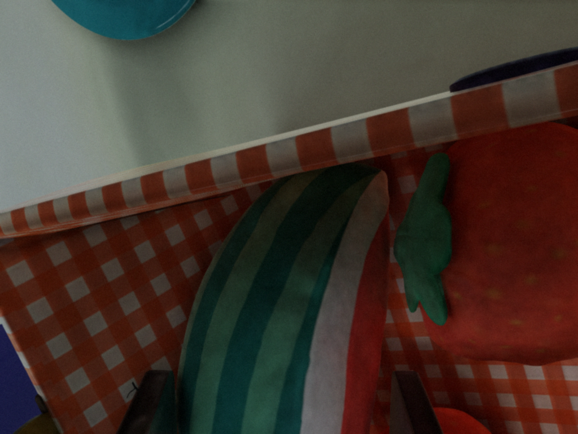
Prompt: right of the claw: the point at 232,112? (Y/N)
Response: N

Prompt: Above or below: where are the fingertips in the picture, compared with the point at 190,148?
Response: below

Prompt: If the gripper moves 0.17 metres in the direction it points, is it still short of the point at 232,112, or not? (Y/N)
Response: N

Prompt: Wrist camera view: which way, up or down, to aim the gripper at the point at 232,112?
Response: up

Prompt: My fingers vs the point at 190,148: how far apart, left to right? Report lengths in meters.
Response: 0.03 to the left

